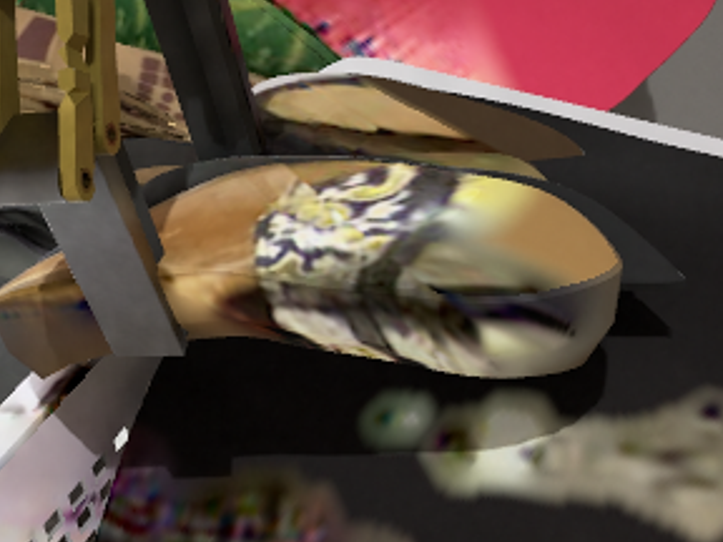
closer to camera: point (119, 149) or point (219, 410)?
point (119, 149)
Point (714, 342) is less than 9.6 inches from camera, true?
No
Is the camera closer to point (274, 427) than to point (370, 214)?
No
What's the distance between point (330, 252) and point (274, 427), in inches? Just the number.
4.9
